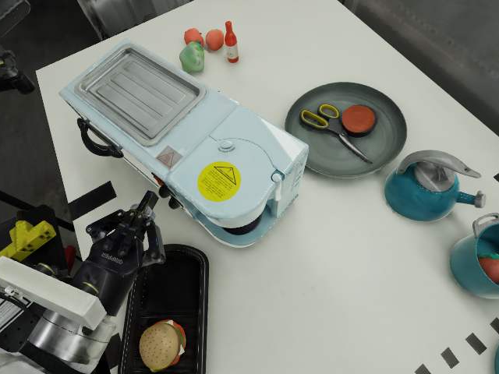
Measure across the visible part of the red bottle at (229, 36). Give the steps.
Actual span ≈ 10.9 cm
Edges: (227, 21), (233, 62)
Span in pixels = √((233 − 227)² + (62 − 21)²) = 41 px
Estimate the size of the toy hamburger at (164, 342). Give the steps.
Actual span ≈ 7.9 cm
Edges: (141, 355), (184, 333)
Span in pixels = √((184 − 141)² + (355 − 333)²) = 48 px
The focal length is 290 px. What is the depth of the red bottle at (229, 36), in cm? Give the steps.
Depth = focal length × actual span ÷ span in pixels = 290 × 10.9 ÷ 41 = 77.1 cm
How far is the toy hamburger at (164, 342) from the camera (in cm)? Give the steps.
Depth = focal length × actual span ÷ span in pixels = 290 × 7.9 ÷ 48 = 47.7 cm
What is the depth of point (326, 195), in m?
0.603
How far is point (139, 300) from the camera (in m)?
0.550
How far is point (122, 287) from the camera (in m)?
0.371
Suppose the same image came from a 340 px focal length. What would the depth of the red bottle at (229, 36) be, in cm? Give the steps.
Depth = focal length × actual span ÷ span in pixels = 340 × 10.9 ÷ 41 = 90.4 cm
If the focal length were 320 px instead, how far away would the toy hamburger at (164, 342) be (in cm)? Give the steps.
Depth = focal length × actual span ÷ span in pixels = 320 × 7.9 ÷ 48 = 52.7 cm
